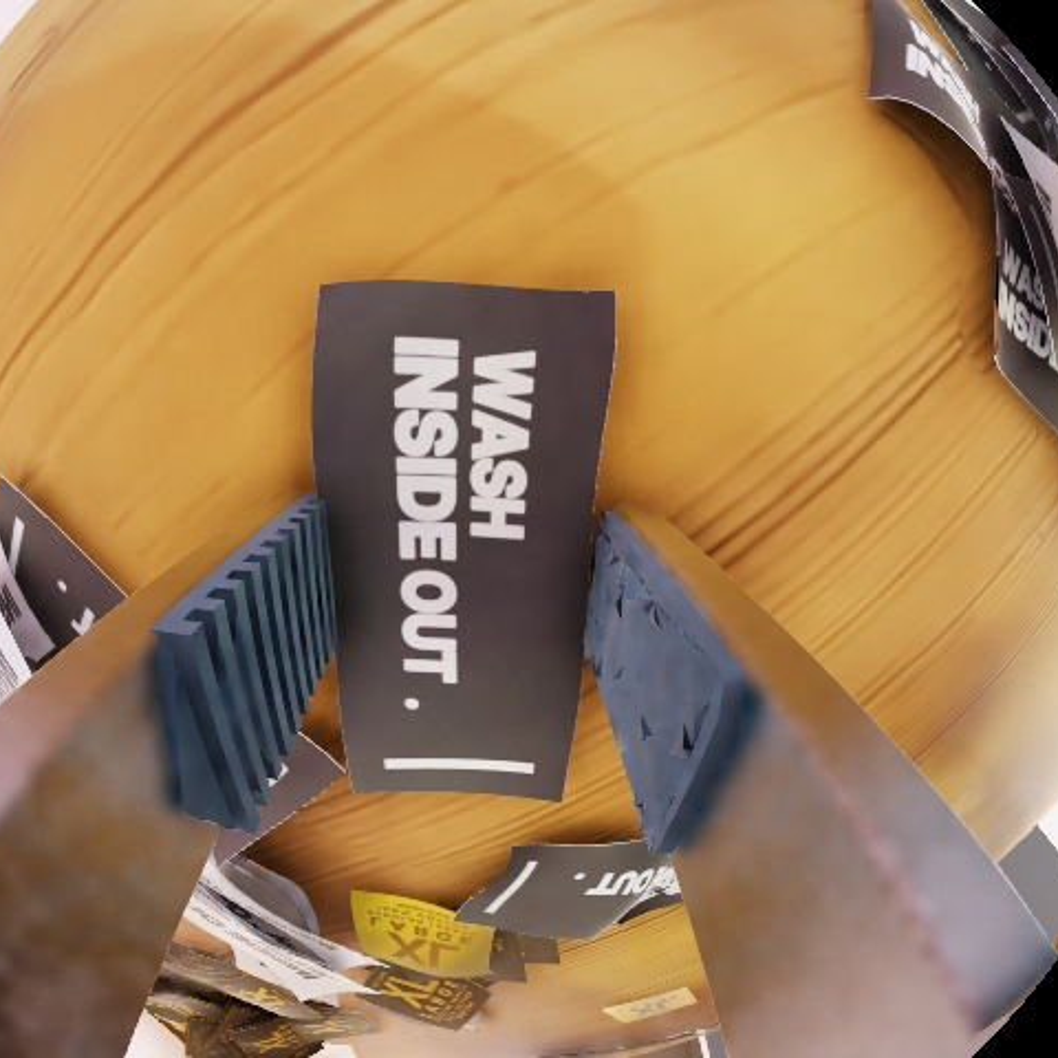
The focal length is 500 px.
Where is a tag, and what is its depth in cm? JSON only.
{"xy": [459, 413], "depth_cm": 6.5}
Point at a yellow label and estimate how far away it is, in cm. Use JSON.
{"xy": [657, 1006], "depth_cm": 14.4}
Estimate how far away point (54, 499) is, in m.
0.07
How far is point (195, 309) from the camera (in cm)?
6.2
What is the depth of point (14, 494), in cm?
6.8
